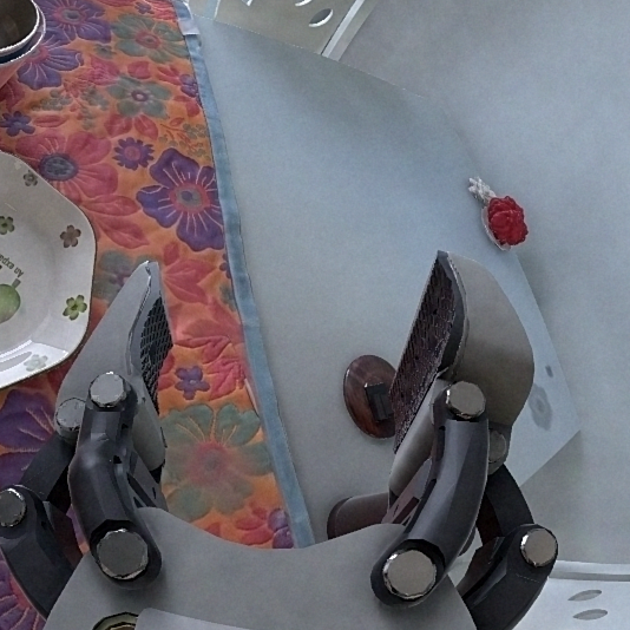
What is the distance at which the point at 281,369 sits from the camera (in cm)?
45.2

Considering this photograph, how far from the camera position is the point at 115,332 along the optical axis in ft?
0.331

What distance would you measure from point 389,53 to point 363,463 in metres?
1.134

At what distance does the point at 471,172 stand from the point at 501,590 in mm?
1013

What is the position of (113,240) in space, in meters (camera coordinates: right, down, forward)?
(-0.177, -0.063, 0.380)

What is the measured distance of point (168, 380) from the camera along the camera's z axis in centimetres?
36.7

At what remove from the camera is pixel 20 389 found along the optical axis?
28.6 centimetres

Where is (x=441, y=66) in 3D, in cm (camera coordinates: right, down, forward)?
(33.1, -62.5, 104.0)

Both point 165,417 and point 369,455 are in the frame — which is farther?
point 369,455

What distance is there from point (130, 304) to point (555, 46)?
1077mm

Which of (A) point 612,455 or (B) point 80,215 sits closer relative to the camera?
(B) point 80,215

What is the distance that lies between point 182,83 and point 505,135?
29.50 inches

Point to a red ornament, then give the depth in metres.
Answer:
(504, 218), 0.832 metres

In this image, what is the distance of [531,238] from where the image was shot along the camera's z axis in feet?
3.037

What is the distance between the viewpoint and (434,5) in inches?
40.27

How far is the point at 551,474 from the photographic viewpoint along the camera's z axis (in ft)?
2.991

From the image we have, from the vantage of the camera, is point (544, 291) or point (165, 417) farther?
point (544, 291)

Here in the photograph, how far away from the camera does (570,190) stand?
0.845 metres
